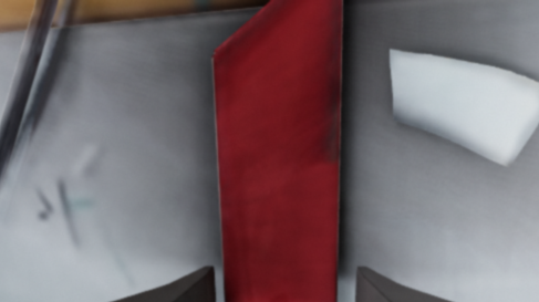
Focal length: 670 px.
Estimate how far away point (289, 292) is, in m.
0.196
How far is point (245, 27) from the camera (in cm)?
17.3
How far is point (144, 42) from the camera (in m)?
0.184
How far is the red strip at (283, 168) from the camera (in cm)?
18.3
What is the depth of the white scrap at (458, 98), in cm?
18.5
